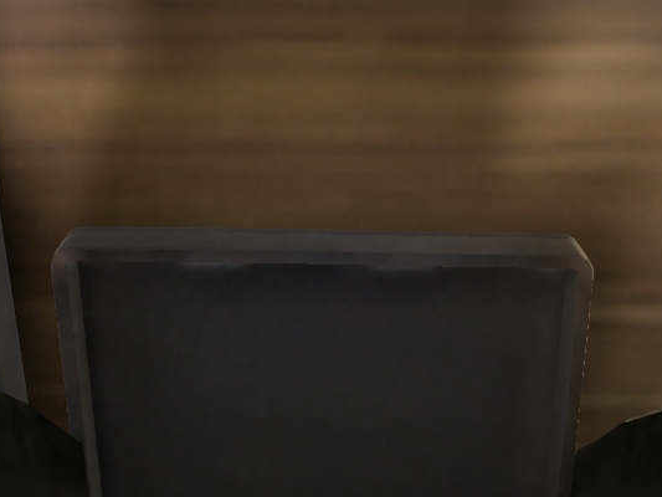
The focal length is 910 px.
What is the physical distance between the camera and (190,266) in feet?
0.296

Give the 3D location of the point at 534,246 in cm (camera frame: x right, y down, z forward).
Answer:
(2.0, 0.0, 8.7)

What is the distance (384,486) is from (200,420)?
0.072 feet

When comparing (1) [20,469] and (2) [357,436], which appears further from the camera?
(2) [357,436]

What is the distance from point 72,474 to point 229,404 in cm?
1.7

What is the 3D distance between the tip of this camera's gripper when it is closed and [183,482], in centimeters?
1.7

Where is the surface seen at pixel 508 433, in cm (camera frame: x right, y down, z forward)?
(1.9, 2.0, 9.9)

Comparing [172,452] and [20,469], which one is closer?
[20,469]

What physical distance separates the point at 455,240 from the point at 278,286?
18mm

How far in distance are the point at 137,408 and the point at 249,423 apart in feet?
0.040

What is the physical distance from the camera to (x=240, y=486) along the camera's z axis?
0.101 meters

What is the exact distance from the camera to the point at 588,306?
8.8 centimetres

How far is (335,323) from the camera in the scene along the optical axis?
0.305ft

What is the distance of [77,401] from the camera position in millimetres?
91

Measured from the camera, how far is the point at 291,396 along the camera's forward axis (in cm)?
9.7

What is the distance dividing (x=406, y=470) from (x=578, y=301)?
2.8cm

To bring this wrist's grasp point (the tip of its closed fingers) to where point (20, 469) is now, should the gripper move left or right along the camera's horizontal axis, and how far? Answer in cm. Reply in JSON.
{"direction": "left", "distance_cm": 2.5}

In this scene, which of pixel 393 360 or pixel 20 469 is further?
pixel 393 360

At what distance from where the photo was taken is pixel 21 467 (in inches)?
2.93

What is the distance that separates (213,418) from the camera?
97mm

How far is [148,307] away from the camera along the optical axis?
0.301 feet

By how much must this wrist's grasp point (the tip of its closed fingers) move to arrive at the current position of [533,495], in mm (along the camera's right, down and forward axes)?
(23, 7, 2)

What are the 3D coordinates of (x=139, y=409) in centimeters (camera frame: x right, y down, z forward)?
(-2.1, 1.7, 9.7)
